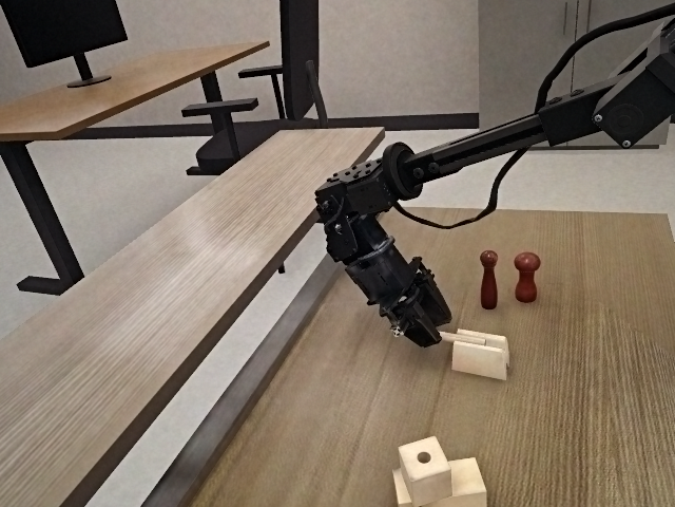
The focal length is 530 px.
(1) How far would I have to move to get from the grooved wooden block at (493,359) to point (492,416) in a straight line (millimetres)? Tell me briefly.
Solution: Roughly 53 mm.
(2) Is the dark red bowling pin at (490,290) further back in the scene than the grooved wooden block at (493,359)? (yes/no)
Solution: Yes
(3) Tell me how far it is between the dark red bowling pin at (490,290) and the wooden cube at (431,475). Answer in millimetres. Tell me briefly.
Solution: Straight line: 272 mm.
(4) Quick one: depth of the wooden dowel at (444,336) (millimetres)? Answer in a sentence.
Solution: The depth is 516 mm.
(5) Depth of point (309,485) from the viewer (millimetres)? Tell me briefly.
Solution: Maybe 432 mm.
